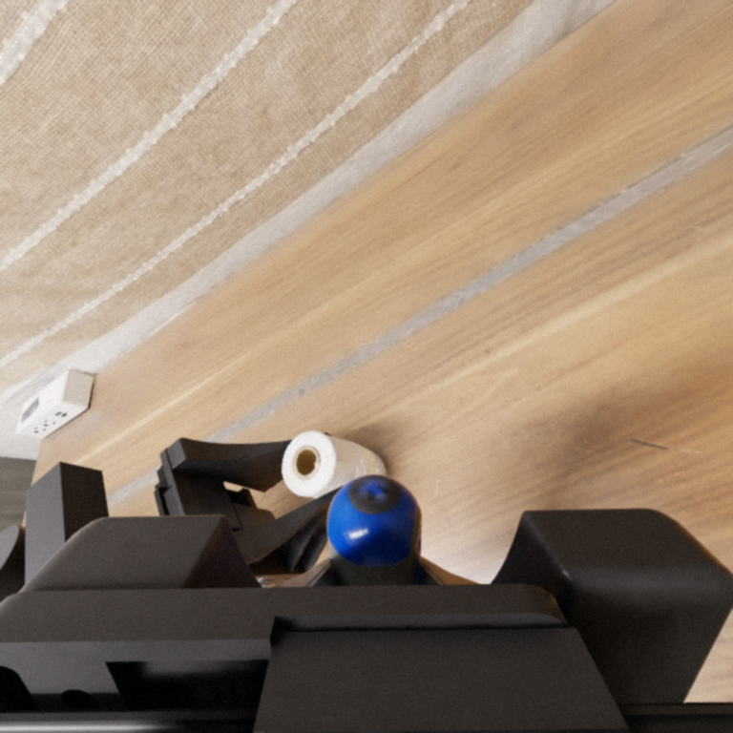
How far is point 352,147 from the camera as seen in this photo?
0.474m

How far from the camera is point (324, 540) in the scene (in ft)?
0.893

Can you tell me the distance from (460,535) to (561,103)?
1.556ft

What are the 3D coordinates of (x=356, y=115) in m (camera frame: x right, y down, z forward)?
(-0.013, -0.315, 0.443)

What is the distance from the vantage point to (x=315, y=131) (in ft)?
1.460

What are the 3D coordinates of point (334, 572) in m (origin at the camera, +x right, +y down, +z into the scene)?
(-0.011, 0.072, 0.123)

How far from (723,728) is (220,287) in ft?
2.119

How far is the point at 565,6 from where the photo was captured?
16.55 inches

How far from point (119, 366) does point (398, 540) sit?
2.359 feet

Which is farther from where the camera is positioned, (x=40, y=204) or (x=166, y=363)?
(x=166, y=363)

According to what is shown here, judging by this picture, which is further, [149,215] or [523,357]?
[149,215]

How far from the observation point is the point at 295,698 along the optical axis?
29 mm

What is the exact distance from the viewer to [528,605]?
0.034 m

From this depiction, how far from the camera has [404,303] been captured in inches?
15.83

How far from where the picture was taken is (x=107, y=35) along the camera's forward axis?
328 mm

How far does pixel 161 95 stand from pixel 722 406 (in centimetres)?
57.3

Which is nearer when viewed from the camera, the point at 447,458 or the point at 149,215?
the point at 447,458
